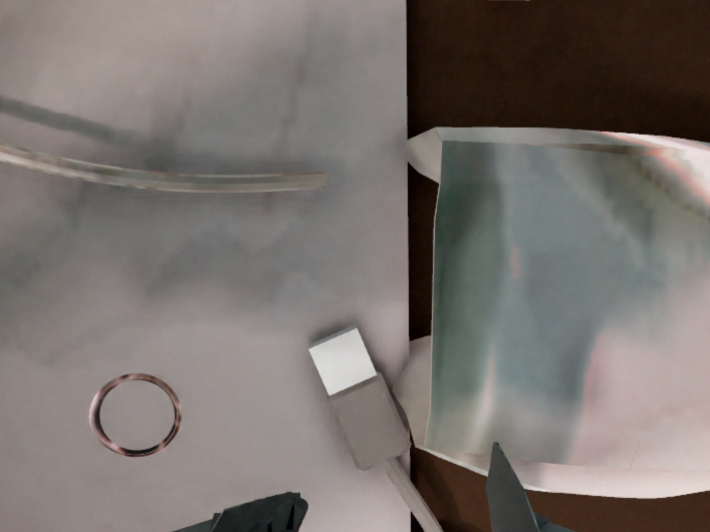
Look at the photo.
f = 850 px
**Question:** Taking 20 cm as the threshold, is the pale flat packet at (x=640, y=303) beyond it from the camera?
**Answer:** Nope.

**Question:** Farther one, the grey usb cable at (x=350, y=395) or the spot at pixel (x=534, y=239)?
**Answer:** The grey usb cable at (x=350, y=395).

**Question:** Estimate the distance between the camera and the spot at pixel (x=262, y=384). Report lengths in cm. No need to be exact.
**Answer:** About 20 cm.

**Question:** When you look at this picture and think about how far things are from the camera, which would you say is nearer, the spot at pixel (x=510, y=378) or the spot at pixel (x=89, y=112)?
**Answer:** The spot at pixel (x=510, y=378).

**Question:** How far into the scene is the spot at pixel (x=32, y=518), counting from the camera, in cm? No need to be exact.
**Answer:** About 20 cm.

